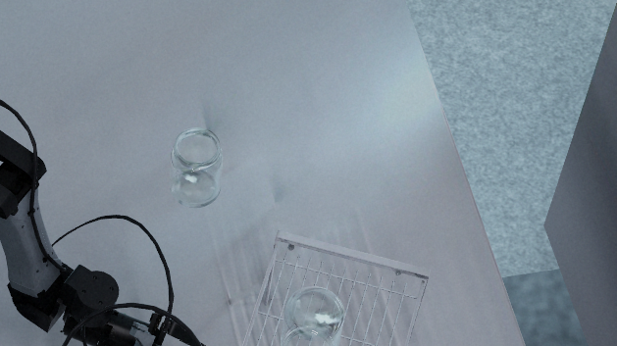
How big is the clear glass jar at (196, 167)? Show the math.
Physical size ≈ 12.6 cm
Edge pixels: (196, 127), (196, 207)
Size in pixels = 207 - 127 = 80 px
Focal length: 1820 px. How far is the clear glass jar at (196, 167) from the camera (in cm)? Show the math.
Distance from the camera = focal length · physical size / size in pixels = 1820 · 12.6 / 80 = 286.6 cm
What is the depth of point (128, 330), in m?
2.457
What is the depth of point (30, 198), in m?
2.331
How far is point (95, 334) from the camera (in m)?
2.456
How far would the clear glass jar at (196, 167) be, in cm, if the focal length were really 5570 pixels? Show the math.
Distance from the camera = focal length · physical size / size in pixels = 5570 · 12.6 / 80 = 877.3 cm
